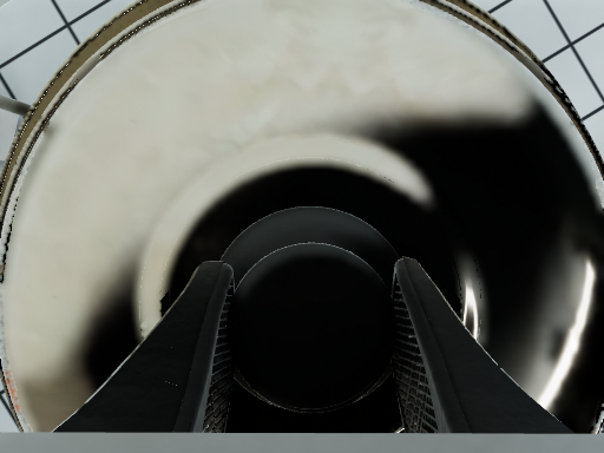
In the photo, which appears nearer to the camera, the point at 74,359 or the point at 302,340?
the point at 302,340

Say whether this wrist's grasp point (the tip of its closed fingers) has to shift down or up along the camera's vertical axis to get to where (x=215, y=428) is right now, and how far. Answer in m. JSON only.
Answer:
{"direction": "down", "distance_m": 0.023}

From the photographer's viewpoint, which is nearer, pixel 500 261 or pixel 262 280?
pixel 262 280

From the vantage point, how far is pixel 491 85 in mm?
166

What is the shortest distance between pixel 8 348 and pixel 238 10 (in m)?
0.115

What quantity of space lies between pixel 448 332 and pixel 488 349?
0.055 metres

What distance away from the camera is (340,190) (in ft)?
0.515

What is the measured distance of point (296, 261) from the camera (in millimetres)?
126

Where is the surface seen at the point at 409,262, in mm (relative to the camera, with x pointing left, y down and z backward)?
(-24, 8, -134)

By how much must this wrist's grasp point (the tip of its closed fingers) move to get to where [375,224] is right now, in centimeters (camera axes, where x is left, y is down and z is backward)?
(-1.7, -1.6, -1.6)

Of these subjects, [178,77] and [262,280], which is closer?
[262,280]

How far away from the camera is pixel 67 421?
90mm

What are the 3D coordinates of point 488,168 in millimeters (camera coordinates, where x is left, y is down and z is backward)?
(-50, -16, -161)

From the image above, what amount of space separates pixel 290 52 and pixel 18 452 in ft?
0.507

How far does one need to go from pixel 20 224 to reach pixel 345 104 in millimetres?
96

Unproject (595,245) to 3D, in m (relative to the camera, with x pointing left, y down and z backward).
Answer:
(-0.081, 0.005, -0.166)

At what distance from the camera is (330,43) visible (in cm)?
16.3

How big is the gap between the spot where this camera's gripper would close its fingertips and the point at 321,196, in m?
0.029

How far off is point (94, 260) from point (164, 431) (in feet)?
0.277

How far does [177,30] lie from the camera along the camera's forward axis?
0.170m

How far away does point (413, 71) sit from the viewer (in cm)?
16.3

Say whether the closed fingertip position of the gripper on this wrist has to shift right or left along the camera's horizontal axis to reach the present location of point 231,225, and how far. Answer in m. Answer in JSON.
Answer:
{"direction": "left", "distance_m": 0.020}

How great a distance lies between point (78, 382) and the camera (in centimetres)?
16.2

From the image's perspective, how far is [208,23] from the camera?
0.168 metres

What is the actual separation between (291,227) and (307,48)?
1.94 inches
